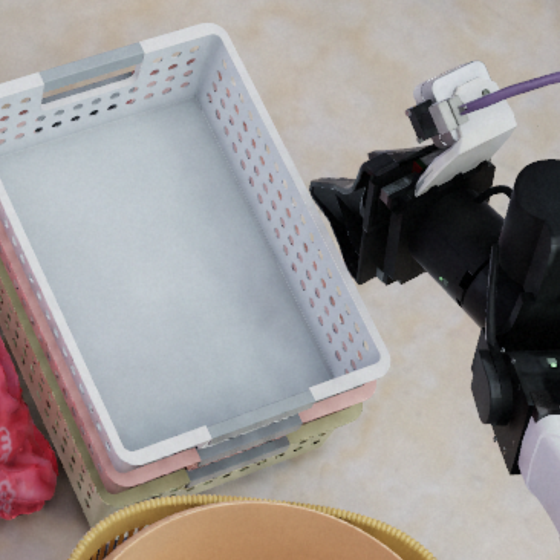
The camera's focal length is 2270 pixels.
the pink plastic basket at pixel (x=100, y=453) z distance from camera ... 5ft
the spot at (x=6, y=420) z-depth ... 5ft
distance camera to the green plastic basket at pixel (x=242, y=464) ... 5ft
the white plastic basket at pixel (x=153, y=185) observed depth ... 5ft
farthest of the spot at (x=169, y=531) and the spot at (x=113, y=225) ... the spot at (x=113, y=225)
